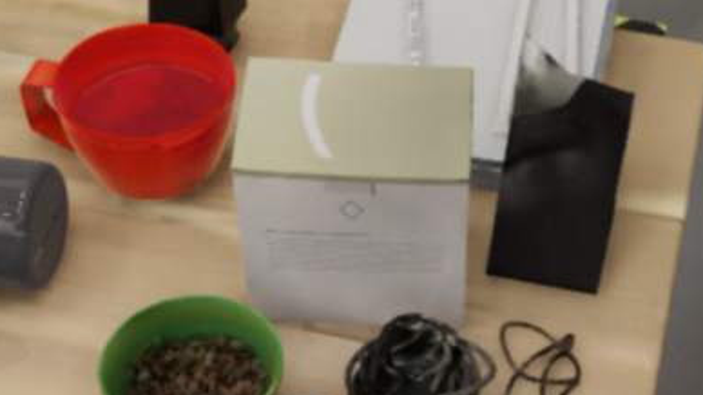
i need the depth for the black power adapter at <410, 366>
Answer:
1018 millimetres
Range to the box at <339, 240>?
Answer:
1048 millimetres
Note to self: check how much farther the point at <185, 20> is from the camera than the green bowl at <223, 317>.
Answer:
228 millimetres
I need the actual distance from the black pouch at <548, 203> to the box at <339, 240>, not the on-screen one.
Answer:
174 millimetres
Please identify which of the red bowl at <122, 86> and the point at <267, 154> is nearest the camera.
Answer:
the point at <267, 154>
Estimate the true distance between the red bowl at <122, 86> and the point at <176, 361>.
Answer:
284 millimetres
